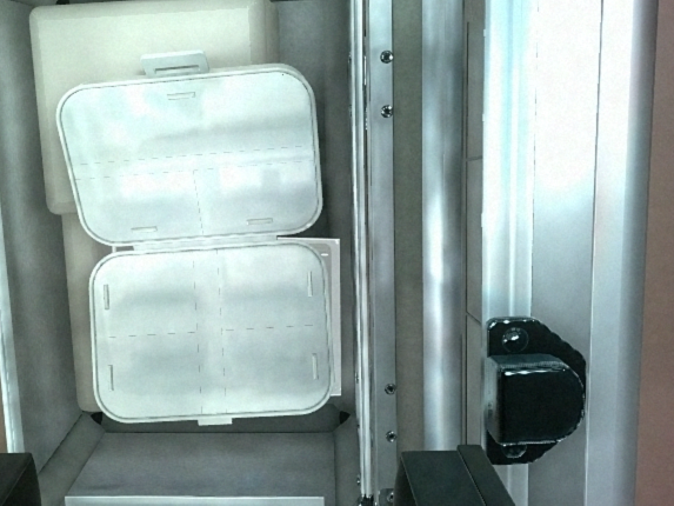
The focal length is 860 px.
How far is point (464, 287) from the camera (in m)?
0.326
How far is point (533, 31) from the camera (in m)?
0.170
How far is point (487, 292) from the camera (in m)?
0.180
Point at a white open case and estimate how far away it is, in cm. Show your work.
Position in the image: (173, 140)
Endpoints: (180, 51), (215, 424)
Size in pixels = sqrt((215 - 180)**2 + (424 - 51)**2) = 375 px
True size ~ 16.1 cm
Distance = focal length * true size / size in pixels = 860 * 16.1 / 375 = 36.9 cm
